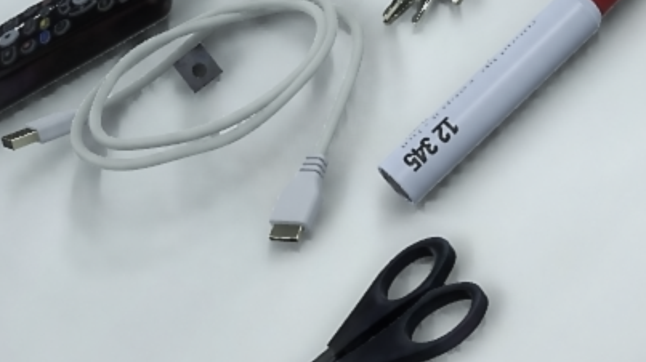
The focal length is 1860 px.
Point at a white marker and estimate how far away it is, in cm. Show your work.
Pixel: (547, 42)
Edge pixels: (392, 188), (589, 0)
Apparent size = √((589 - 392)² + (188 - 0)²) = 272 px
True size ≈ 9.7 cm
Depth = focal length · true size / apparent size = 1860 · 9.7 / 272 = 66.3 cm
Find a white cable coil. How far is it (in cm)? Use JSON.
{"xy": [306, 191], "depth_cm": 67.4}
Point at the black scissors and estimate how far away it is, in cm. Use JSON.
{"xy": [379, 351], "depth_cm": 59.6}
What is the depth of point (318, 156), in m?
0.685
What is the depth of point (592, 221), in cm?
59.6
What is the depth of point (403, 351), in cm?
59.0
